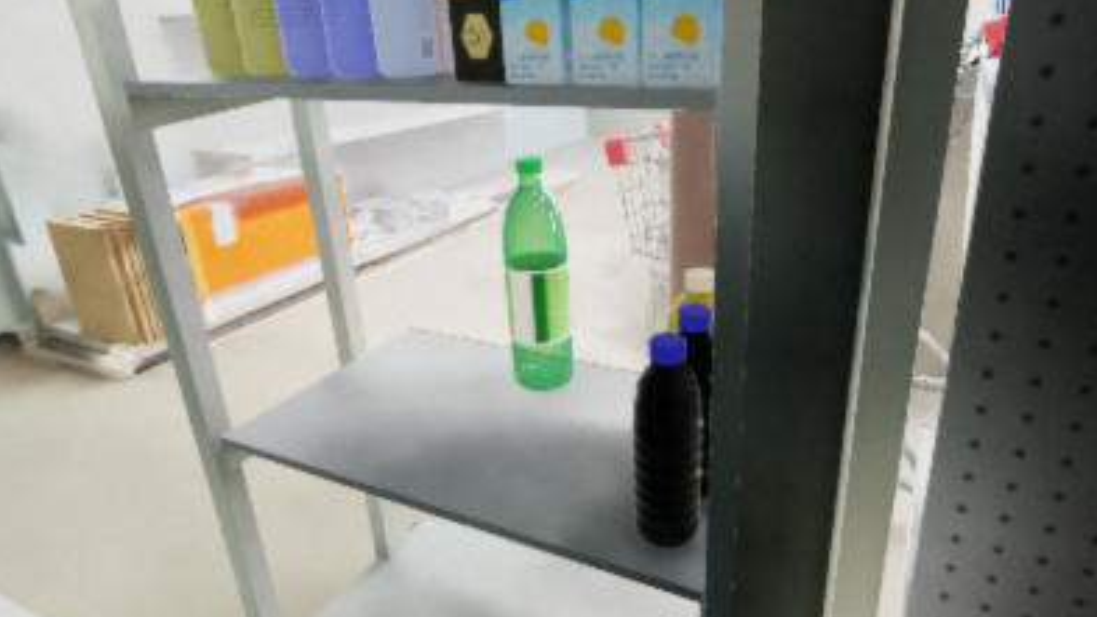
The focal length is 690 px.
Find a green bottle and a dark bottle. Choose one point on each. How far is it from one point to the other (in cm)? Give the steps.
Green bottle: pixel (540, 233), depth: about 83.0 cm
Dark bottle: pixel (660, 389), depth: about 57.7 cm
Difference across the image: about 19.9 cm
Depth difference = 83.0 - 57.7 = 25.3 cm
Straight-line distance = sqrt(difference across the image^2 + depth difference^2) = sqrt(19.9^2 + 25.3^2) = 32.2 cm
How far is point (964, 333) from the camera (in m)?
0.416
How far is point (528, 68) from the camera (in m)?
0.508
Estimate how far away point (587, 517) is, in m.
0.677
